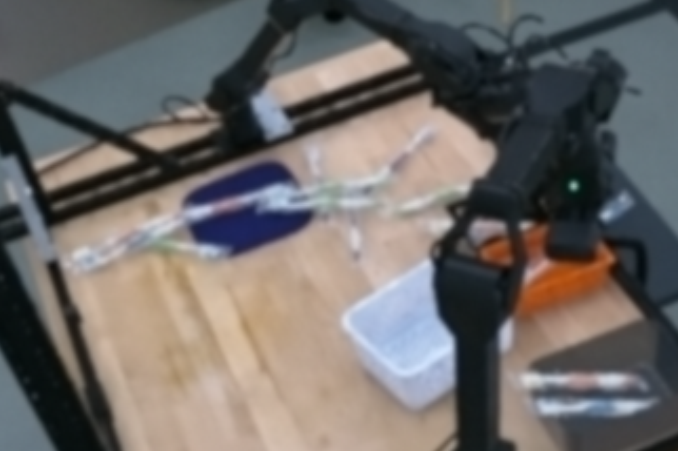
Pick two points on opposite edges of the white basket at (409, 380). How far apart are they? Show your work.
Actual size ≈ 16.5 cm
Edges: (381, 289), (445, 391)
Apparent size = √((445 - 381)² + (391 - 289)²) = 120 px
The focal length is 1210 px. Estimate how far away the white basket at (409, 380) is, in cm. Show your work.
Distance from the camera = focal length · actual size / apparent size = 1210 · 16.5 / 120 = 166.4 cm
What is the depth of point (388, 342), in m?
1.690
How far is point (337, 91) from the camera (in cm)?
209.2
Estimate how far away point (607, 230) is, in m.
2.323
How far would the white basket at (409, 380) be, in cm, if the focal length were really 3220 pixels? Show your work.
Distance from the camera = focal length · actual size / apparent size = 3220 · 16.5 / 120 = 442.8 cm
